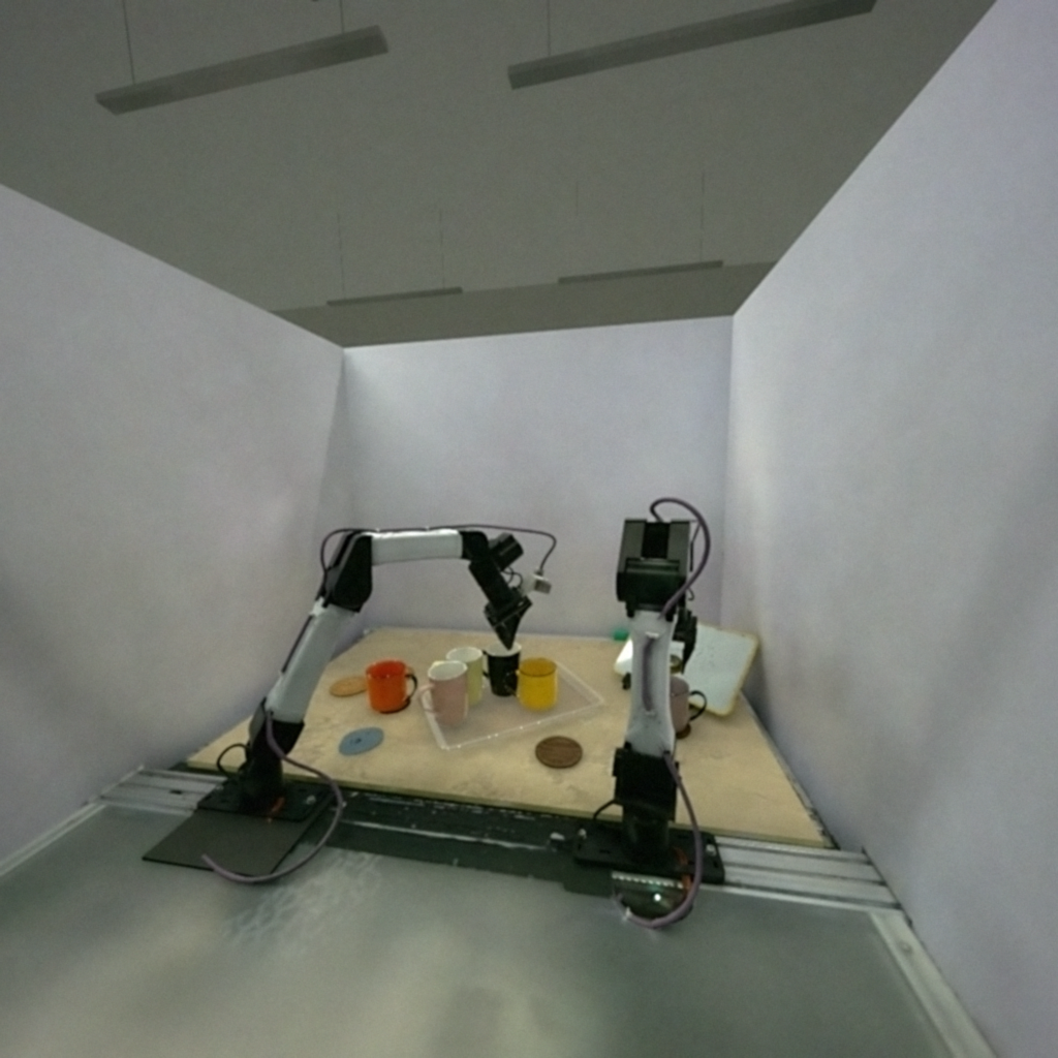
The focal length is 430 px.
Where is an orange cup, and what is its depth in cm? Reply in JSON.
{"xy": [380, 688], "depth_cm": 95.3}
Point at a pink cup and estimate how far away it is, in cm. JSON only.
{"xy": [445, 703], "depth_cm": 88.3}
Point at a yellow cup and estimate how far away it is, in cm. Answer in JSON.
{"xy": [531, 670], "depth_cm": 102.7}
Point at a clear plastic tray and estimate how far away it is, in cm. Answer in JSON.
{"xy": [504, 718], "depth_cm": 93.0}
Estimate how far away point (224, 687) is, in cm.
97.1
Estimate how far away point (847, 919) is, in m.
0.50
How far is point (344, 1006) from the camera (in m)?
0.43
